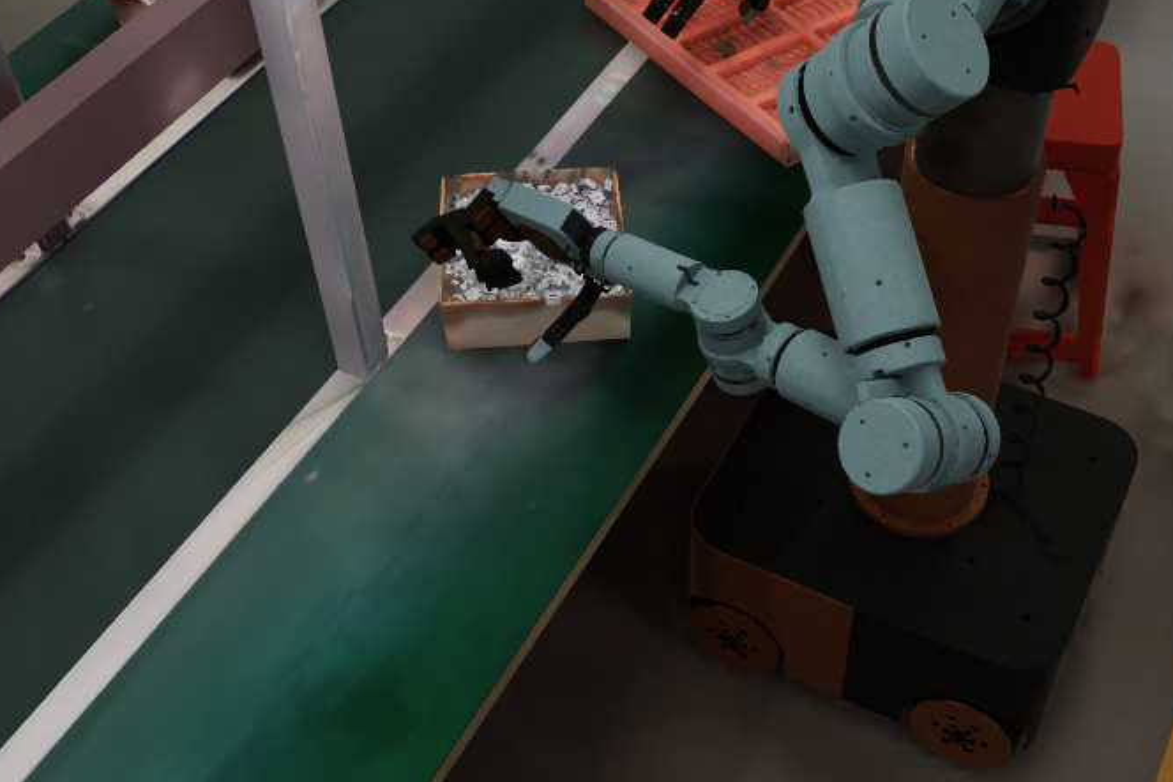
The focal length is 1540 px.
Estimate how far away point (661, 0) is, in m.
1.832
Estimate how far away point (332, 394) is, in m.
1.642
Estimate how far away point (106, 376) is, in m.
1.679
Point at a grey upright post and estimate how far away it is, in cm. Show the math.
Location: (341, 221)
Opposite edges: (290, 165), (347, 153)
Size in pixels = sqrt((347 - 290)^2 + (165 - 153)^2) = 58 px
Actual size ≈ 5.5 cm
Depth = focal length * actual size / size in pixels = 1540 * 5.5 / 58 = 146.0 cm
